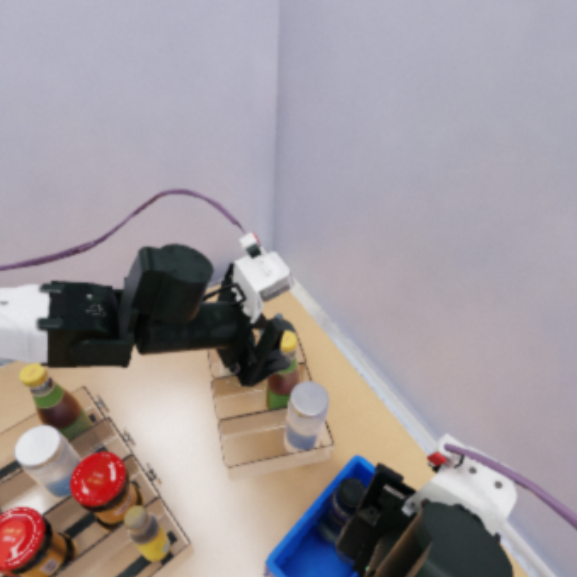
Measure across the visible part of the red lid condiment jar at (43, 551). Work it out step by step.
Physical size ≈ 7.6 cm
Edges: (20, 576), (63, 532)
Size in pixels = √((63 − 20)² + (576 − 532)²) = 62 px
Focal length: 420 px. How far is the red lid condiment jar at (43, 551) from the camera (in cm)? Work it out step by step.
Distance from the camera = focal length × physical size ÷ size in pixels = 420 × 7.6 ÷ 62 = 51.5 cm
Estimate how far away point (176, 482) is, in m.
0.662
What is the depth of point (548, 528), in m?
0.583
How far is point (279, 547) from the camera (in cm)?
53.0
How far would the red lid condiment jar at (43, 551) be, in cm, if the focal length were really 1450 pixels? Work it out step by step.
Distance from the camera = focal length × physical size ÷ size in pixels = 1450 × 7.6 ÷ 62 = 177.7 cm
